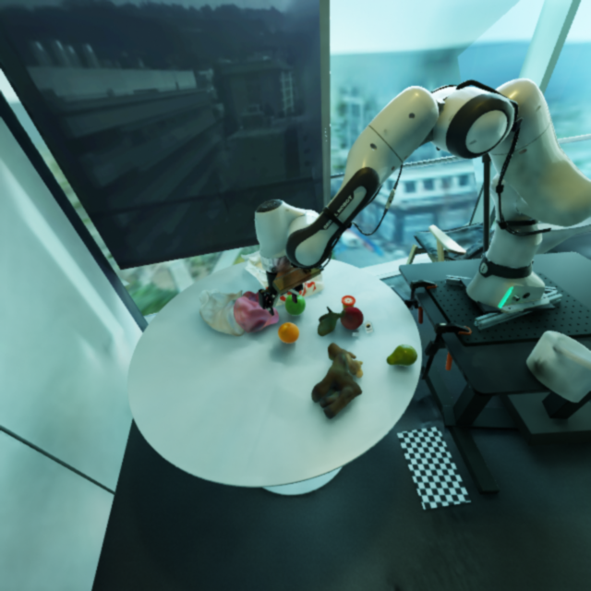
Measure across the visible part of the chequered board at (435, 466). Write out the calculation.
True size ≈ 21.4 cm
Endpoints: (412, 475), (453, 460)
Apparent size = √((453 − 412)² + (475 − 460)²) = 44 px
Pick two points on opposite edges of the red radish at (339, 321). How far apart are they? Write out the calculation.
True size ≈ 14.8 cm
Endpoints: (319, 321), (362, 321)
Apparent size = 362 − 319 = 43 px
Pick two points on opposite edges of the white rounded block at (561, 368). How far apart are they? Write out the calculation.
True size ≈ 13.1 cm
Endpoints: (549, 388), (579, 342)
Apparent size = √((579 − 549)² + (388 − 342)²) = 55 px
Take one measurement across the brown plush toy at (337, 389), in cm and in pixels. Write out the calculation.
True size ≈ 18.9 cm
Endpoints: (327, 417), (351, 352)
Apparent size = √((351 − 327)² + (417 − 352)²) = 69 px
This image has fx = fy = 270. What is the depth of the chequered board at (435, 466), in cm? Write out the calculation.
Distance from the camera = focal length × true size ÷ apparent size = 270 × 21.4 ÷ 44 = 131.3 cm
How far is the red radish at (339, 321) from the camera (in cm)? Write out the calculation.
Distance from the camera = focal length × true size ÷ apparent size = 270 × 14.8 ÷ 43 = 92.9 cm
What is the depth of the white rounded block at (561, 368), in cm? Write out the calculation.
Distance from the camera = focal length × true size ÷ apparent size = 270 × 13.1 ÷ 55 = 64.3 cm
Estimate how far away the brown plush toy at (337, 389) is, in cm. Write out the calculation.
Distance from the camera = focal length × true size ÷ apparent size = 270 × 18.9 ÷ 69 = 74.0 cm
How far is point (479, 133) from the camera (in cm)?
47.5
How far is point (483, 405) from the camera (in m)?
1.24
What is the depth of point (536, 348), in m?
0.67
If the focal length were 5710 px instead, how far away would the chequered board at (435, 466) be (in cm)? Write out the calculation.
Distance from the camera = focal length × true size ÷ apparent size = 5710 × 21.4 ÷ 44 = 2777.1 cm
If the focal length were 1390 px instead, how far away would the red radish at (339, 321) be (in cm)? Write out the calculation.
Distance from the camera = focal length × true size ÷ apparent size = 1390 × 14.8 ÷ 43 = 478.4 cm
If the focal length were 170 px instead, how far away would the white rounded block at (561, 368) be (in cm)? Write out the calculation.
Distance from the camera = focal length × true size ÷ apparent size = 170 × 13.1 ÷ 55 = 40.5 cm
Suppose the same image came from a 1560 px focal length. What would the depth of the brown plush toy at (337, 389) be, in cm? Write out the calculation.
Distance from the camera = focal length × true size ÷ apparent size = 1560 × 18.9 ÷ 69 = 427.3 cm
